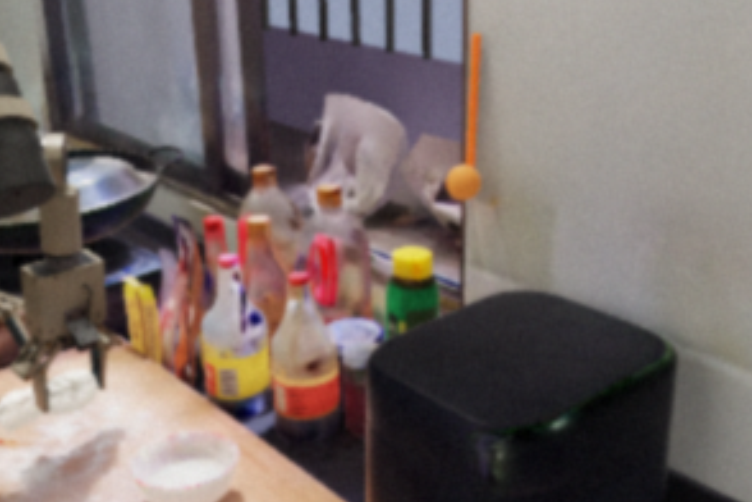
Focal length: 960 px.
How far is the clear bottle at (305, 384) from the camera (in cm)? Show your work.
True size ≈ 20.8 cm
Endpoints: (301, 287), (308, 442)
Size in the image = √((308 - 301)² + (442 - 287)²) = 155 px
Distance from the camera = focal length · true size / size in the image = 960 · 20.8 / 155 = 128.8 cm
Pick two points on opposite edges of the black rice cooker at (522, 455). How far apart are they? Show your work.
True size ≈ 31.8 cm
Endpoints: (366, 455), (669, 455)
Size in the image = 669 - 366 = 303 px
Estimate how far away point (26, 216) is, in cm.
139.1
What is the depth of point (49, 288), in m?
1.090
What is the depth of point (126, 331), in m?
1.540
